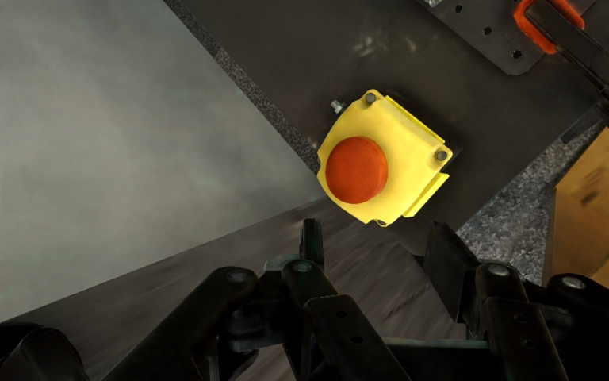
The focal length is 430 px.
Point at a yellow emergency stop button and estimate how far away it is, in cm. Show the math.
Pixel: (388, 155)
Edges: (335, 122), (429, 197)
Span in the image = √((429 − 335)² + (197 − 122)²) = 120 px
Actual span ≈ 8.2 cm
Depth = focal length × actual span / span in the image = 430 × 8.2 / 120 = 29.4 cm
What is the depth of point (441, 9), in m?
0.299
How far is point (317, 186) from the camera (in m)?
1.192
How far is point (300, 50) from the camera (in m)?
0.374
